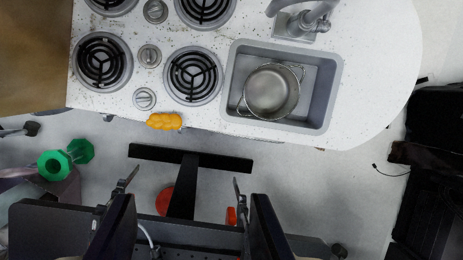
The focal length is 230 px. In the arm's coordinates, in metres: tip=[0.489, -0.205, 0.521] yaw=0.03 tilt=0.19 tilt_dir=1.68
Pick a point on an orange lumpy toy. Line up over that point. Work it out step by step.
Orange lumpy toy: at (157, 123)
Spot straight below the gripper: (202, 108)
Gap right in the picture ≈ -0.099 m
Gap up in the picture ≈ -0.032 m
Picture right, in the arm's axes = (cos(yaw), sin(yaw)) = (cos(0.03), sin(0.03)) = (1.000, 0.030)
Picture up, in the arm's axes = (-sin(yaw), cos(yaw)) = (-0.030, 1.000)
Move = gap right × picture right + gap up × picture up = -0.099 × (1.000, 0.030) + (-0.032) × (-0.030, 1.000) = (-0.098, -0.035) m
Target = tip + move = (0.489, -0.205) + (-0.098, -0.035) = (0.391, -0.240) m
Length of the move = √((-0.098)² + (-0.035)²) = 0.104 m
Lined up to begin with (within 0.02 m)? 0.104 ≥ 0.02, so no
